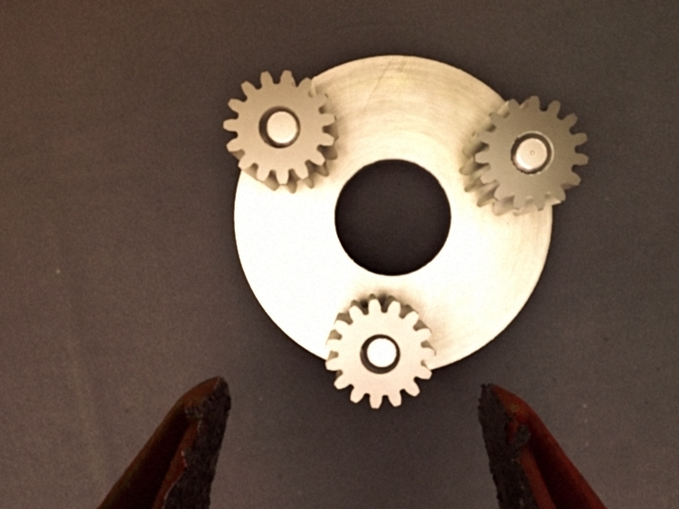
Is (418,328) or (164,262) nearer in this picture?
(418,328)

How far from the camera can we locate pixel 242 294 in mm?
202

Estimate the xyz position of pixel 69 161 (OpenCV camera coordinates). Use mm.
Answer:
(-122, -41, 206)

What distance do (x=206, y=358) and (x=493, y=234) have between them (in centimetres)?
14.1

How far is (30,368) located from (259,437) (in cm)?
11.2

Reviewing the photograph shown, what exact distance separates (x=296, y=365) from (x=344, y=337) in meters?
0.046

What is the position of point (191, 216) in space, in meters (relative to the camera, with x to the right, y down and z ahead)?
(-0.067, -0.016, 0.203)

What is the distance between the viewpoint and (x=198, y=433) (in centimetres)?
8.3

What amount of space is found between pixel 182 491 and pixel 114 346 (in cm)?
15.3

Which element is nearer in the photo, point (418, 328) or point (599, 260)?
point (418, 328)

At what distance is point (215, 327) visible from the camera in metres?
0.202

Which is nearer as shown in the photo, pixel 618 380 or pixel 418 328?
pixel 418 328

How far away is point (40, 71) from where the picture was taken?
0.207 m

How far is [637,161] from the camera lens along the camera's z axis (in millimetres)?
195

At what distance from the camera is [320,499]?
19.9 centimetres

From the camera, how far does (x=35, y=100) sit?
0.207 metres

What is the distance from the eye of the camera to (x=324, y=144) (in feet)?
0.545
